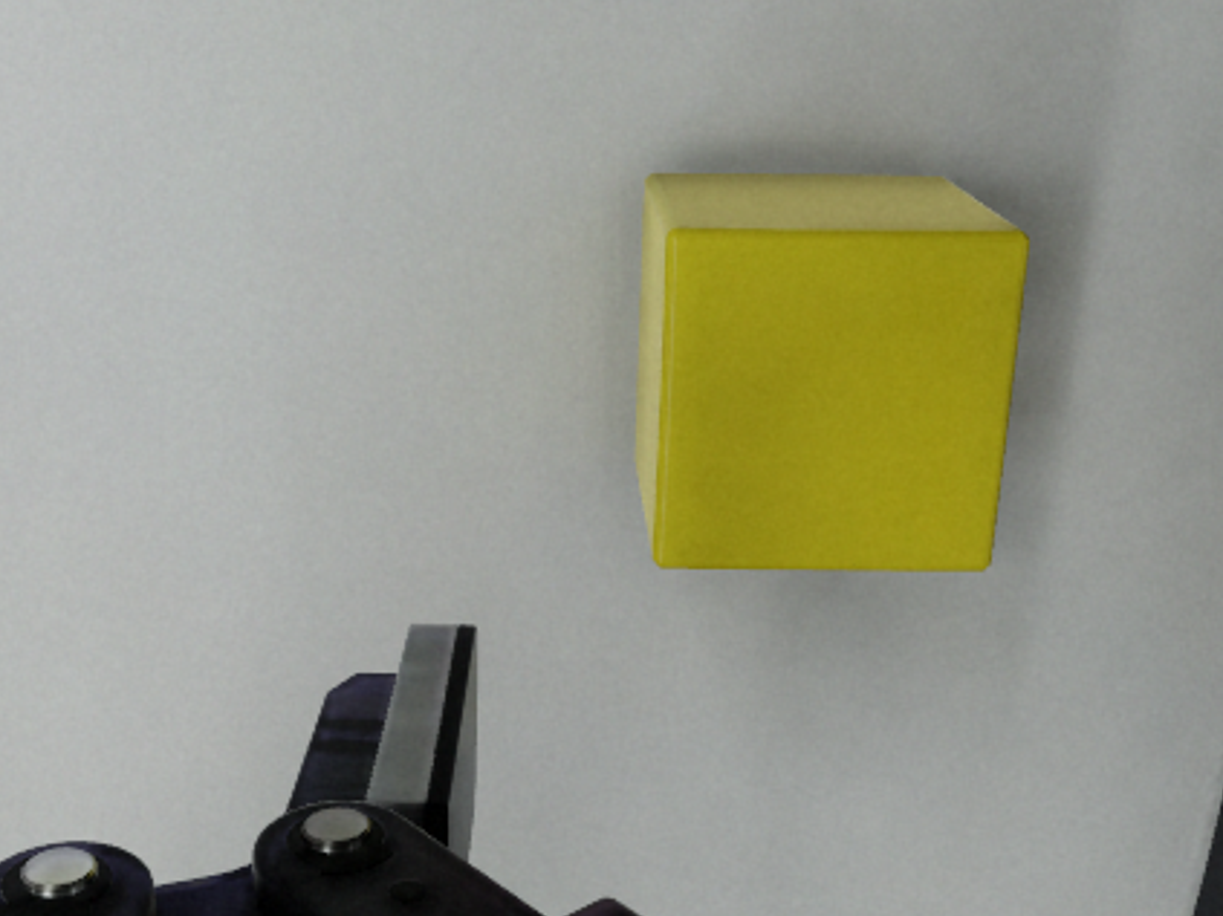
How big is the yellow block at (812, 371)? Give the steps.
Physical span ~ 5.6 cm
Edge pixels: (639, 369), (1014, 375)
Span in the image = sqrt((1014 - 639)**2 + (375 - 369)**2) = 375 px
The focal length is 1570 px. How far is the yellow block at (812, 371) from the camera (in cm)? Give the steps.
Distance from the camera = focal length * physical span / span in the image = 1570 * 5.6 / 375 = 23.4 cm
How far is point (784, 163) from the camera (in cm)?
25.4
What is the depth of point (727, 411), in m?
0.218
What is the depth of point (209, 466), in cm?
27.3
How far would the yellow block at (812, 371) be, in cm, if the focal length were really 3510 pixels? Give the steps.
Distance from the camera = focal length * physical span / span in the image = 3510 * 5.6 / 375 = 52.4 cm
